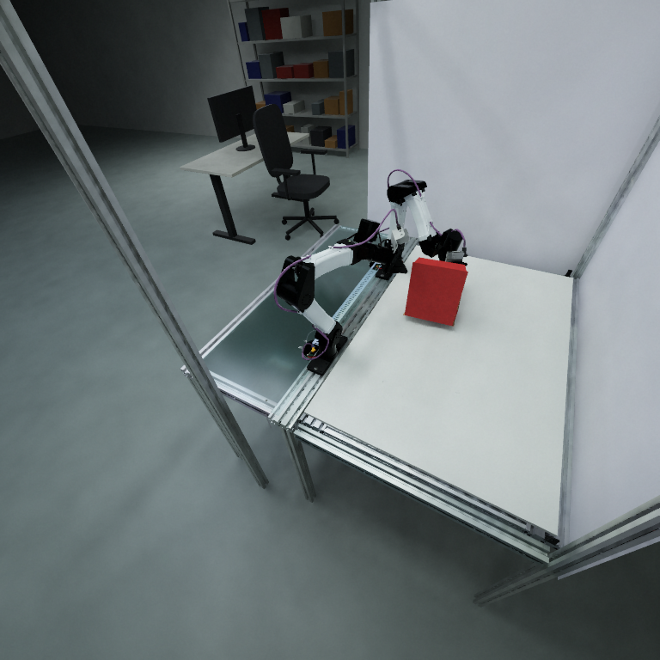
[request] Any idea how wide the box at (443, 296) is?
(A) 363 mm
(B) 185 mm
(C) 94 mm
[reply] (B)
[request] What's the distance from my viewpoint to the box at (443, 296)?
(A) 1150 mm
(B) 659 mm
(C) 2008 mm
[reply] (A)
